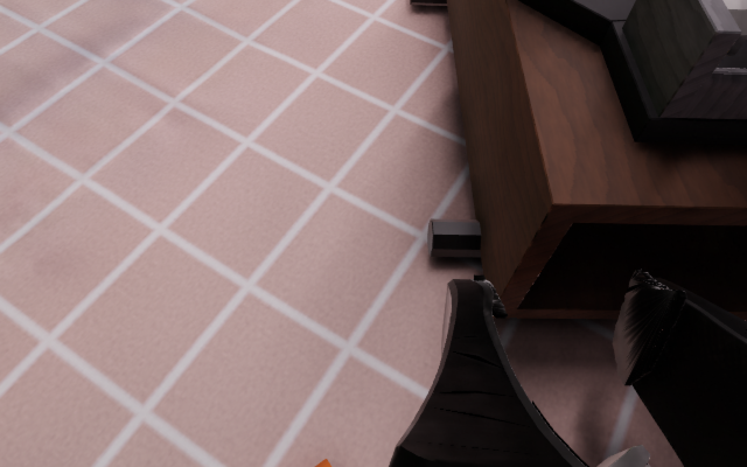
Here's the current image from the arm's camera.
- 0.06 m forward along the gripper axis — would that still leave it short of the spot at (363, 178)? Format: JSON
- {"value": true}
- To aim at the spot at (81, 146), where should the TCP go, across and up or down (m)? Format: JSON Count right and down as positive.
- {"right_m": -0.151, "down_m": -0.007}
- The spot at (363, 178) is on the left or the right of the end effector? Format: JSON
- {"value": "left"}
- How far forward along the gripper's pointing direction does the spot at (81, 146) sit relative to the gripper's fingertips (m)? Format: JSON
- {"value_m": 0.098}
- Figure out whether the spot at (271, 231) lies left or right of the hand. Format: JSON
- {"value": "left"}
